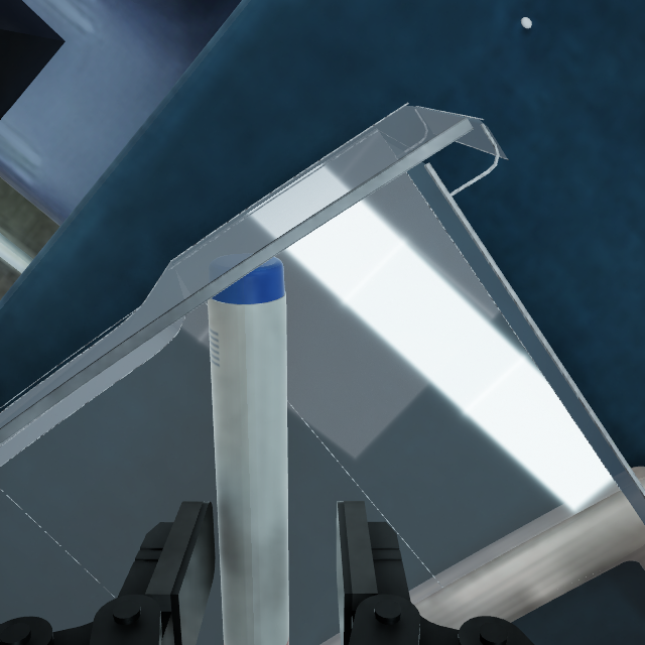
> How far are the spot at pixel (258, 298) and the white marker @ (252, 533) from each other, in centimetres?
6.0 centimetres
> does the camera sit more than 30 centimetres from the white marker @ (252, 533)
nope
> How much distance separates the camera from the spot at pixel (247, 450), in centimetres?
16.2 centimetres
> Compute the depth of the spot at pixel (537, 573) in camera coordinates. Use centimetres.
19.9 centimetres
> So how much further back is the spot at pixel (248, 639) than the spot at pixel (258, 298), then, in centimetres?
2.9 centimetres
